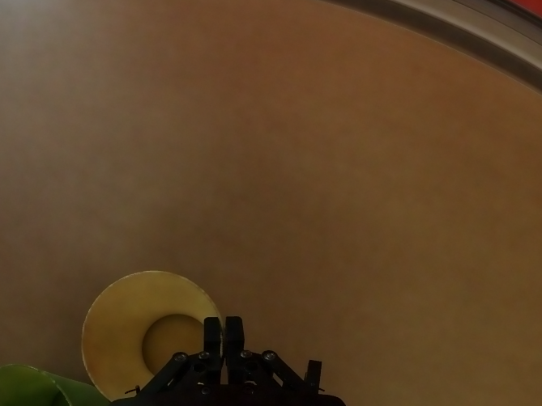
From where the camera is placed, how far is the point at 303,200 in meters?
0.29

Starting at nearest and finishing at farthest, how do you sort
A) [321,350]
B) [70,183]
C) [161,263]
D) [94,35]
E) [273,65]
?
[321,350], [161,263], [70,183], [273,65], [94,35]

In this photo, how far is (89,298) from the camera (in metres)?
0.24

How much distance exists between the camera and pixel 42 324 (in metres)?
0.23

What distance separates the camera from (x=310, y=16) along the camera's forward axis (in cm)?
40.1

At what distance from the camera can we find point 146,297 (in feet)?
0.66

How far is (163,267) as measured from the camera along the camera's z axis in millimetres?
260

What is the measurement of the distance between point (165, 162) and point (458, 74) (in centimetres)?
34.5

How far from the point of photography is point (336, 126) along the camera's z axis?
0.33 metres

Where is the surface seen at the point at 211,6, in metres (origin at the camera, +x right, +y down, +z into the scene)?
(-0.065, -0.250, 0.406)

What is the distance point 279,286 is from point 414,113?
0.719 feet

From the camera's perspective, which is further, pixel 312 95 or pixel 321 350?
pixel 312 95

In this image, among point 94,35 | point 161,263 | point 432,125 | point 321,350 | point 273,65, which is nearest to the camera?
point 321,350

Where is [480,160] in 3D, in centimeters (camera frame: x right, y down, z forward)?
(21.1, -4.0, 31.9)

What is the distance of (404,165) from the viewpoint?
1.020 ft

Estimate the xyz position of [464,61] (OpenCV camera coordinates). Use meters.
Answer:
(0.250, -0.170, 0.385)

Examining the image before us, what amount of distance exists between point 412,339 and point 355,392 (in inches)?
2.29

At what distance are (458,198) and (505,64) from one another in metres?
0.24

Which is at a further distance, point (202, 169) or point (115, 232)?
point (202, 169)

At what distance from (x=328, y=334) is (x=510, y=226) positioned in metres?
0.20

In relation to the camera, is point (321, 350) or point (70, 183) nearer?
point (321, 350)

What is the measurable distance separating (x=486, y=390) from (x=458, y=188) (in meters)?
0.17

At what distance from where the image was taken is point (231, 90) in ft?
1.12
